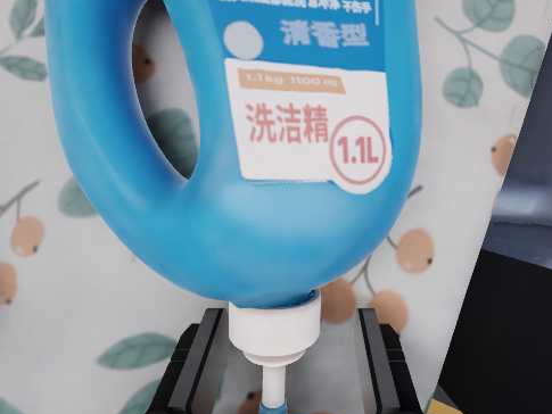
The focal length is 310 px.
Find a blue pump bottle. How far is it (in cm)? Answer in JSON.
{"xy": [326, 137], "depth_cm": 8.9}
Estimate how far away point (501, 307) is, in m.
0.27
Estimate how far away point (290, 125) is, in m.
0.09
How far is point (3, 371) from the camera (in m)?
0.14
